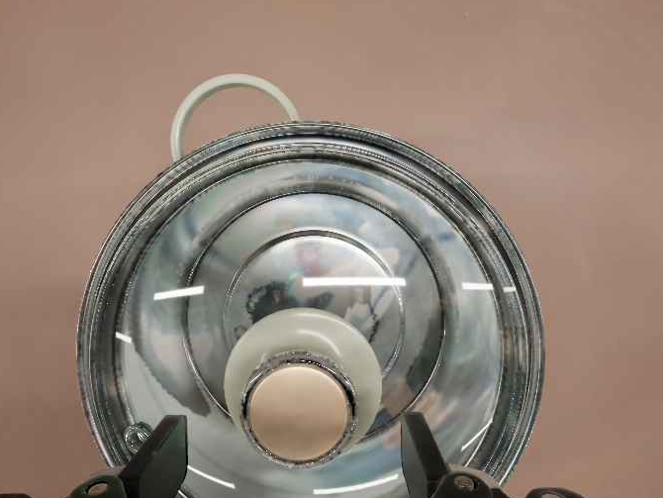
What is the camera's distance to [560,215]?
34.7 cm

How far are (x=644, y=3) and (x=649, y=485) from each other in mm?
400

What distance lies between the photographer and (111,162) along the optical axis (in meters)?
0.341

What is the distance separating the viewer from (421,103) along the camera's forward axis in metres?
0.341

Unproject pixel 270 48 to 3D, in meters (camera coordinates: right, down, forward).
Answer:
(-0.050, -0.165, 0.338)

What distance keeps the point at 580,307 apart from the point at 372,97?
0.807ft

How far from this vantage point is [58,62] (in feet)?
1.106

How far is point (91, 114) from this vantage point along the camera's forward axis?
0.339 metres

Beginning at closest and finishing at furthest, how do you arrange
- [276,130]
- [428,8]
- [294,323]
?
[294,323]
[276,130]
[428,8]

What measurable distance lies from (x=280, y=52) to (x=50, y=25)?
192 mm

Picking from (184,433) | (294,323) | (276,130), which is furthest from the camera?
(276,130)

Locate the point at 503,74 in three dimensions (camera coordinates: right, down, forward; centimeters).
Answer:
(14.0, -14.2, 34.1)

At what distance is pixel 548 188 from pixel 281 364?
11.43 inches

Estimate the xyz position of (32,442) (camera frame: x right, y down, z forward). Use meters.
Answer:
(-0.262, 0.169, 0.353)

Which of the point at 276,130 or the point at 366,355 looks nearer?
the point at 366,355

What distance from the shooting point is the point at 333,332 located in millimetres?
179

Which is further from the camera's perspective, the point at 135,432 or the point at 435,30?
the point at 435,30

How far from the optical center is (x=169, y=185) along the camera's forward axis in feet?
0.695

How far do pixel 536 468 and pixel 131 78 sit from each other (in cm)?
47.5

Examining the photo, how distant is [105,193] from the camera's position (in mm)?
343

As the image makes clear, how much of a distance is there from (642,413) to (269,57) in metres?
0.432

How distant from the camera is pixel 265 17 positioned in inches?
13.26

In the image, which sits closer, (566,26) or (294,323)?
(294,323)
